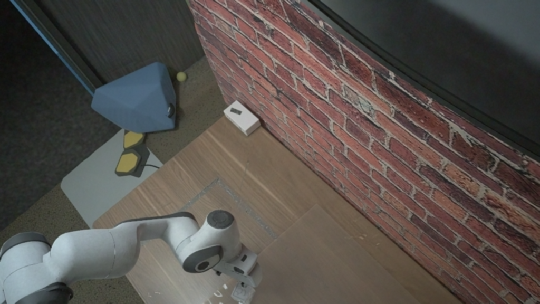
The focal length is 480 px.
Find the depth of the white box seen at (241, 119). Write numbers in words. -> one hundred eighty-seven centimetres
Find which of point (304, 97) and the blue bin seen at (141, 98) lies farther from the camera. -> the blue bin seen at (141, 98)
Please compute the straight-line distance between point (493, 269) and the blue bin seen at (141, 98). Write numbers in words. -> two hundred seventeen centimetres
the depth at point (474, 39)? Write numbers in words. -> one hundred sixty-eight centimetres
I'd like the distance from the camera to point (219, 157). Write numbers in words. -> one hundred eighty-five centimetres
